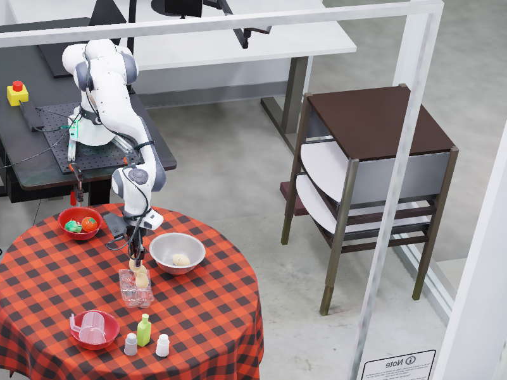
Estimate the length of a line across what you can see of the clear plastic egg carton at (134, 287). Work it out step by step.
Physical size ≈ 10.5 cm
Endpoints: (121, 289), (151, 286)
Size in the image = √((151 − 121)² + (289 − 286)²) = 30 px
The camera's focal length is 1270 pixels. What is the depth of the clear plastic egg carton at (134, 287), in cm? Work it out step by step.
Depth = focal length × physical size ÷ size in the image = 1270 × 10.5 ÷ 30 = 444.5 cm
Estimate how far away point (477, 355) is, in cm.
356.9
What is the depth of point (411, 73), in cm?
563.9
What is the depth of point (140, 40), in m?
5.775
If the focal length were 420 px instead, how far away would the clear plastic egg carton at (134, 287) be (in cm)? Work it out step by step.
Depth = focal length × physical size ÷ size in the image = 420 × 10.5 ÷ 30 = 147.0 cm
